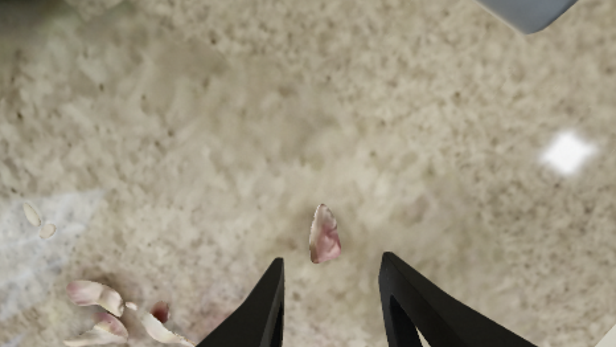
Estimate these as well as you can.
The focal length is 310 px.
Which way is the curled garlic peel at (115, 329), left or right of the gripper jaws?
left
How much do the fingers need to go left or right to get in line with the garlic peel at (77, 294)?
11.4 cm to the left
Does the spot at (150, 192) appear on the left or right relative to the tool tip?
left
Tell me the sideways distance I'd have to cover to line up with the spot at (573, 8).
10.2 cm to the right
Let me know the depth of the curled garlic peel at (115, 329).
14.7 cm
